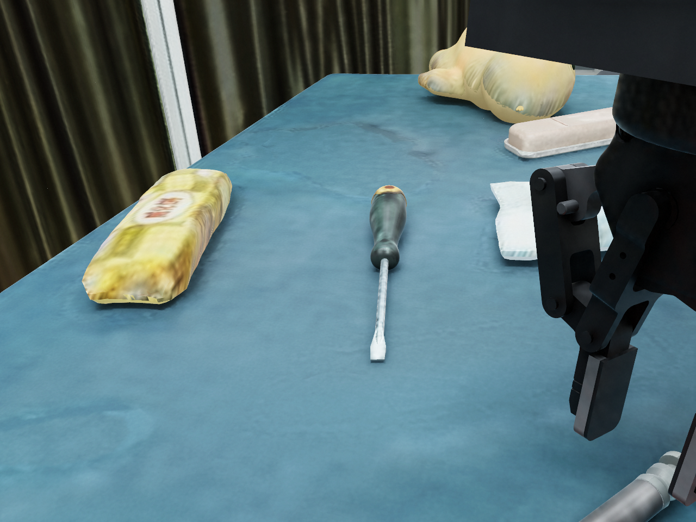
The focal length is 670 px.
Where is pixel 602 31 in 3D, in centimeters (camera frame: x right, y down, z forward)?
(5.9, -5.4, 15.6)

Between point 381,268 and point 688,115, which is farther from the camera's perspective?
point 381,268

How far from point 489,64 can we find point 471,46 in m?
0.59

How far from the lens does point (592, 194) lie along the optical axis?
0.829ft

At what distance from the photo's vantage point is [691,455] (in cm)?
22.9

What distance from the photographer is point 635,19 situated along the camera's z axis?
0.489ft

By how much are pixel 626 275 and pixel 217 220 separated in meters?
0.38

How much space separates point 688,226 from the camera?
0.22 meters

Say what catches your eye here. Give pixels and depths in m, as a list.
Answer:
- black screwdriver (387, 200): 0.517 m
- yellow biscuit pack (130, 270): 0.452 m

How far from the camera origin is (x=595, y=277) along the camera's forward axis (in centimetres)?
24.2

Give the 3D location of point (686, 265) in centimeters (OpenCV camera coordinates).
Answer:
(11.1, 0.1, 21.9)

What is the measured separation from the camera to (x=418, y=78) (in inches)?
33.43

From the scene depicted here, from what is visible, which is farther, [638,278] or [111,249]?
[111,249]

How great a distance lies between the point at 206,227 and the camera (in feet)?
1.67

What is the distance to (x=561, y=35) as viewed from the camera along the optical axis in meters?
0.17

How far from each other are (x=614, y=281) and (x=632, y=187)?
33 mm

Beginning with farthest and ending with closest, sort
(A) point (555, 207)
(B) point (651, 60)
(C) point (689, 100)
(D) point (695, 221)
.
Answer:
(A) point (555, 207), (D) point (695, 221), (C) point (689, 100), (B) point (651, 60)

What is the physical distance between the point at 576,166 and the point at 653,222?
5.6 cm
